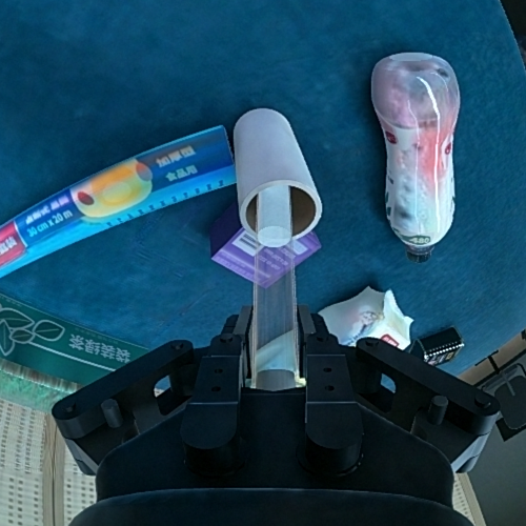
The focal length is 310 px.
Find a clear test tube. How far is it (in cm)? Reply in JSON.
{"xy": [267, 353], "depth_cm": 12.3}
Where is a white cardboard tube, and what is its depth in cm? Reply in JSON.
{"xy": [264, 161], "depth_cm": 15.8}
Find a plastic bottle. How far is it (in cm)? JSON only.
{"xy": [415, 123], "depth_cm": 17.8}
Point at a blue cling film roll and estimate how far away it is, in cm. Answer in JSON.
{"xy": [78, 210], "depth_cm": 18.8}
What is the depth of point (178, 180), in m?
0.19
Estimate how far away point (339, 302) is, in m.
0.41
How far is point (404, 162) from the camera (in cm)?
21.4
